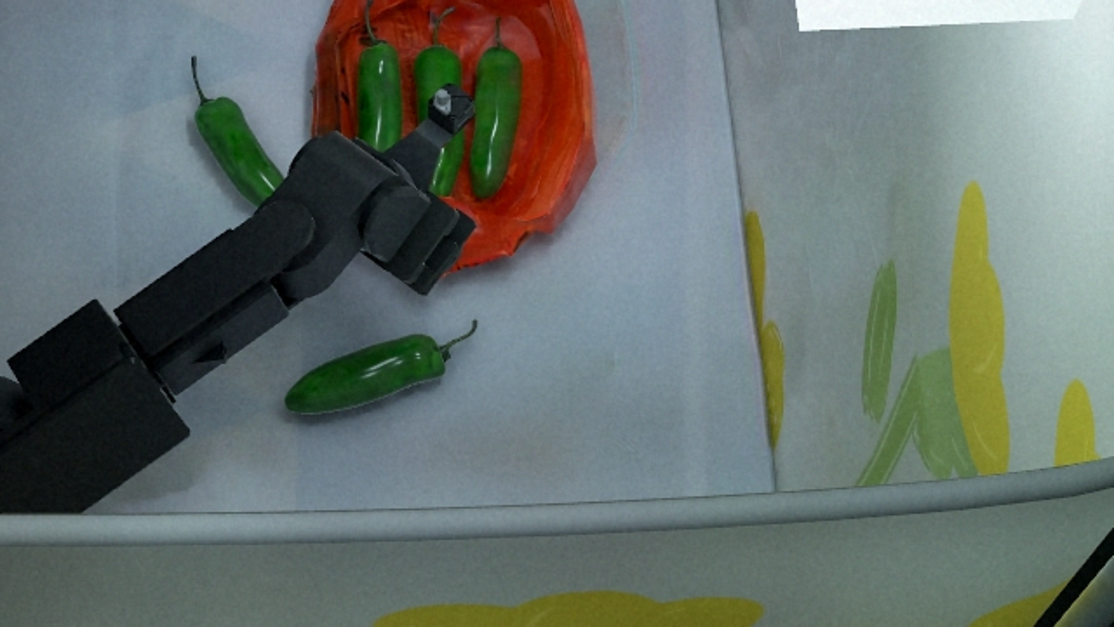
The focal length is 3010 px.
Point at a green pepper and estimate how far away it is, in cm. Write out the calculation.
Pixel: (498, 86)
Edges: (491, 196), (502, 43)
Size in pixels = sqrt((502 - 491)^2 + (196 - 43)^2) = 153 px
Physical size ≈ 13.0 cm
Depth = focal length * physical size / size in pixels = 3010 * 13.0 / 153 = 255.8 cm
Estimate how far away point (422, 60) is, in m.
2.41
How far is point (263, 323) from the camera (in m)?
2.12
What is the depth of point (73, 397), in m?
2.03
